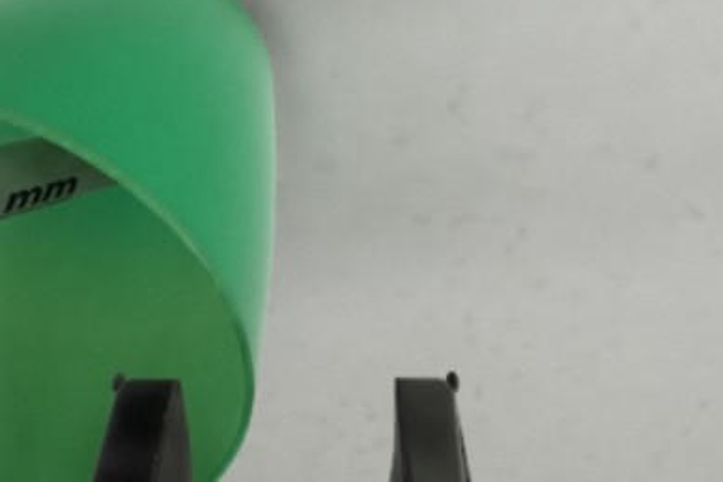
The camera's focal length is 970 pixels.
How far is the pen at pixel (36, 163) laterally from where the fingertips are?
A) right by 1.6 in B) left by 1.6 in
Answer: B
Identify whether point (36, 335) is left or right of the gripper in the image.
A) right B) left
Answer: B
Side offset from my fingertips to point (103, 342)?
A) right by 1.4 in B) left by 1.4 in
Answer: B
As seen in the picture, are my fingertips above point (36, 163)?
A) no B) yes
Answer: A
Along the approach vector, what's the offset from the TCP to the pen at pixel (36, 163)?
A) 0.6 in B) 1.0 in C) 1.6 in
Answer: C
